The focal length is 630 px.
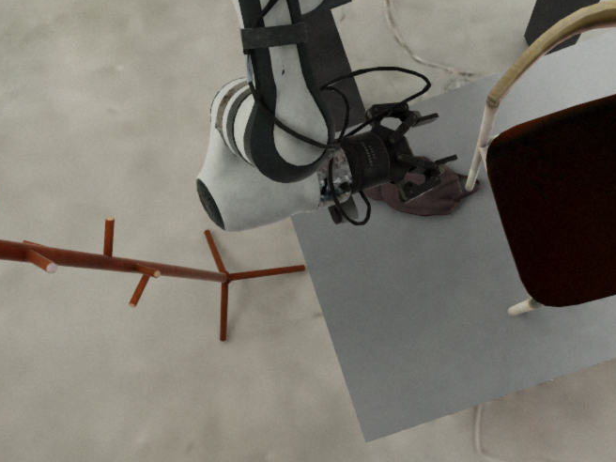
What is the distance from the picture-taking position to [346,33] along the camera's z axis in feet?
8.055

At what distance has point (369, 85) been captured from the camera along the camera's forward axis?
7.915 ft

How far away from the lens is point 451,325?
1.538 meters

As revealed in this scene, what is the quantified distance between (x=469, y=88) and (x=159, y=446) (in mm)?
1707

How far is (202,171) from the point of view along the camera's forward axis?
0.746m

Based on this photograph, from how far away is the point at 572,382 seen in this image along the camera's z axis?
215.7cm

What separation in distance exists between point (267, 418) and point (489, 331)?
43.28 inches

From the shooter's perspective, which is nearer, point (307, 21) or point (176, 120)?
point (307, 21)

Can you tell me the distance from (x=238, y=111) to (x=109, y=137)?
2.065 m

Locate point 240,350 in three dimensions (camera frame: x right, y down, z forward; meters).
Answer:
(-0.246, 0.439, 2.391)

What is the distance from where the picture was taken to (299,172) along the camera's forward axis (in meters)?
0.659

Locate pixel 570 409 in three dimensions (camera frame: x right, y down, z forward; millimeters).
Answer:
(897, 610, 2149)

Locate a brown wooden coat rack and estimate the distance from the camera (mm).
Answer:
[16,251], 1073 mm

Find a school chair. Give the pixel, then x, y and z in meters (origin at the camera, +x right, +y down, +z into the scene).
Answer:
(603, 232), at (0.527, 0.003, 1.096)

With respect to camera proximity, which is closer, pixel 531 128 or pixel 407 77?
pixel 531 128

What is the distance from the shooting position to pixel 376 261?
159.0 cm

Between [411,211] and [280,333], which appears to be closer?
[411,211]

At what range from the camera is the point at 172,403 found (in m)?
2.418

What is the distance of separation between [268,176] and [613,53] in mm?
1258
